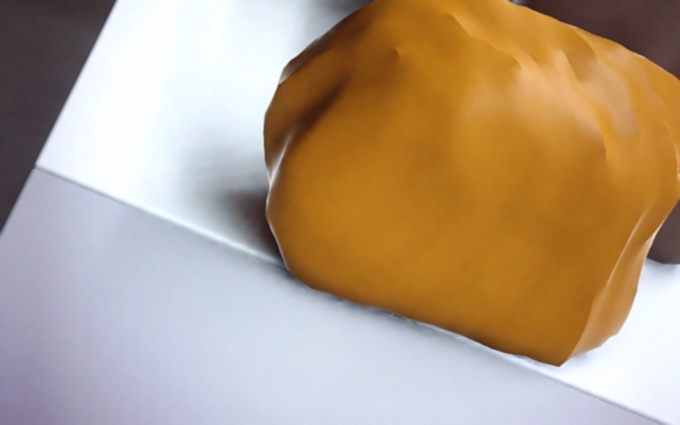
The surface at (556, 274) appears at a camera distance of 62.0 cm.
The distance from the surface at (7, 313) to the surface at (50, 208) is 5.3 cm.
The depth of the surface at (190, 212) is 63.5 cm.
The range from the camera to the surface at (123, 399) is 55.8 cm.
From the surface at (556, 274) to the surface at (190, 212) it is 11.6 cm.
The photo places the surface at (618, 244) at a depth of 61.7 cm.
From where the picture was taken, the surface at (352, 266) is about 61.6 cm away.
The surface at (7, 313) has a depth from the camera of 56.7 cm.
